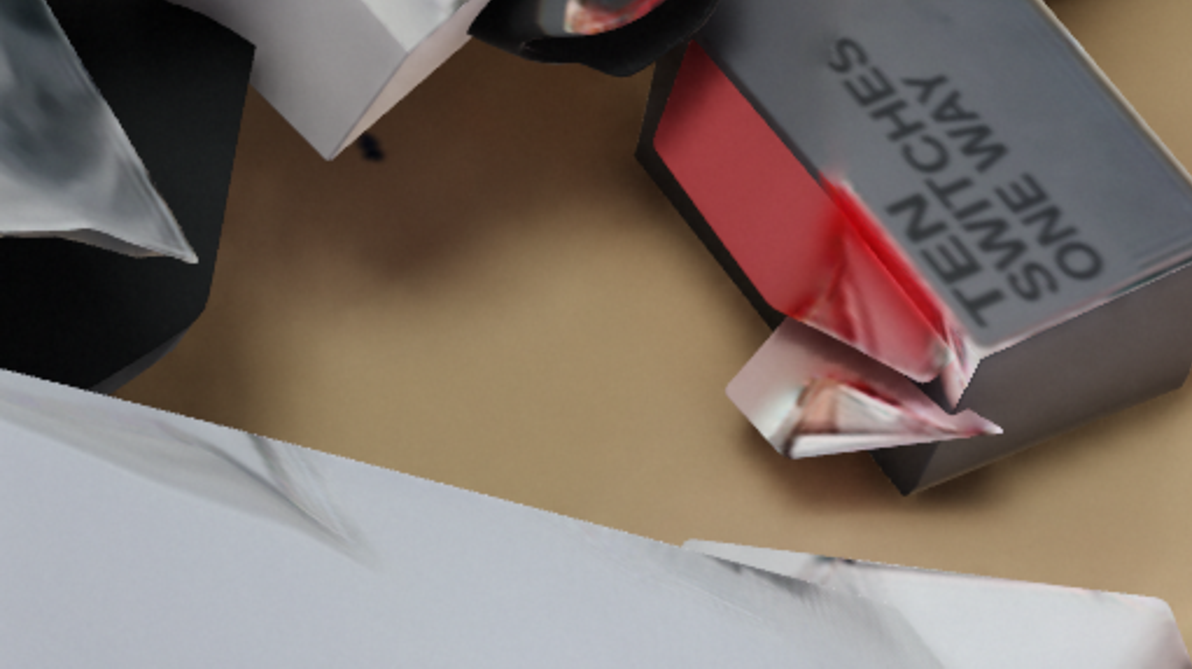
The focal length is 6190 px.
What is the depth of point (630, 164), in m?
1.051
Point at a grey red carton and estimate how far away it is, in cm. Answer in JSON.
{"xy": [913, 171], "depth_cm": 100.3}
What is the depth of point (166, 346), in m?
0.925
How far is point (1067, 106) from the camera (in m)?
1.018
